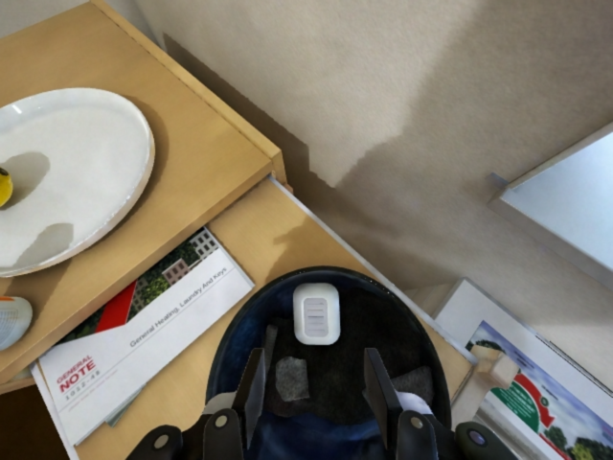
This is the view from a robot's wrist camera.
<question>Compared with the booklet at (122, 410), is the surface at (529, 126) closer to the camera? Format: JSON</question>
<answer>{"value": true}</answer>
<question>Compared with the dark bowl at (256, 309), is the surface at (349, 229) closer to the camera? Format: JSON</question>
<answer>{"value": false}</answer>
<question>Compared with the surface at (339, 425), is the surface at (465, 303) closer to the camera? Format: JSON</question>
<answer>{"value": false}</answer>
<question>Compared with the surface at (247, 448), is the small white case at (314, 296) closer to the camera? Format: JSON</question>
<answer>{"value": false}</answer>
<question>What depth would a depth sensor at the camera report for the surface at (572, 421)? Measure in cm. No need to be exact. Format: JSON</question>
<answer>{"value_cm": 26}</answer>
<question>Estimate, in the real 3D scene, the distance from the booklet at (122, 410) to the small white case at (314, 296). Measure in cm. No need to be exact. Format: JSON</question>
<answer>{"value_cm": 23}</answer>
